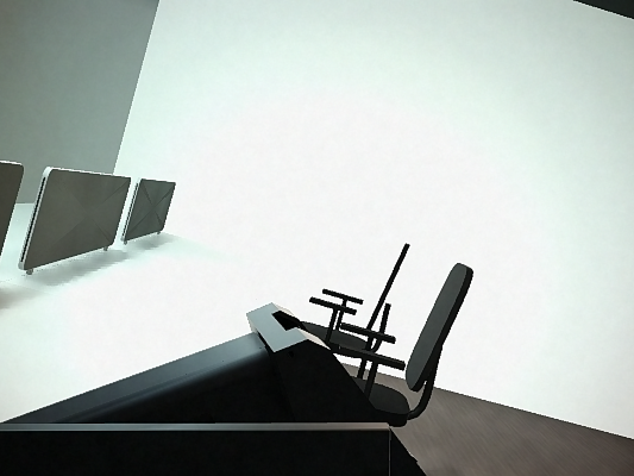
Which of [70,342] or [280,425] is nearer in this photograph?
[280,425]

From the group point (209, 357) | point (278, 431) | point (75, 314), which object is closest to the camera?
point (278, 431)

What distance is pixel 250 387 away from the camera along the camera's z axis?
31.9cm

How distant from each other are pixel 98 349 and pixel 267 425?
169.8 cm

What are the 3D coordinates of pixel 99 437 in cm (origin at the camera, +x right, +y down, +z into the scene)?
(-2.9, 2.7, 10.2)

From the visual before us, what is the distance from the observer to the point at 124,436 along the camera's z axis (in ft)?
0.336

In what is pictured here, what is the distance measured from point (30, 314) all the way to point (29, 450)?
6.178 feet

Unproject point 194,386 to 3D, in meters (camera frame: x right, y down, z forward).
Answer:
(-0.051, 0.062, 0.315)

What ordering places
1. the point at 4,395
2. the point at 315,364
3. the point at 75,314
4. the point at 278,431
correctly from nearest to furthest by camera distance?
the point at 278,431 → the point at 315,364 → the point at 4,395 → the point at 75,314

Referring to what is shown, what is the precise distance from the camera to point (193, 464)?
103mm

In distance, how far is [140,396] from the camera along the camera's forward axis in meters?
0.314

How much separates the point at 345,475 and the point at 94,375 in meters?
1.502

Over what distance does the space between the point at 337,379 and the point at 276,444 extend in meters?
0.210

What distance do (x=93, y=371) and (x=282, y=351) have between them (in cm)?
133.0

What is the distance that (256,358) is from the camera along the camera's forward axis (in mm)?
320

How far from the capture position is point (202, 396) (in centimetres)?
31.5

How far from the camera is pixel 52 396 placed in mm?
1329

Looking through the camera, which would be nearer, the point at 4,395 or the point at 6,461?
the point at 6,461

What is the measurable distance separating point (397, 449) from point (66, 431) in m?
0.236

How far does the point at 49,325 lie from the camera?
1.806 metres

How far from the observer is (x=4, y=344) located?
1.558 m

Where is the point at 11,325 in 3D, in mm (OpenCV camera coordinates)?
(-690, 197, 1715)

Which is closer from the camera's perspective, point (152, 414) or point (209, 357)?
point (152, 414)
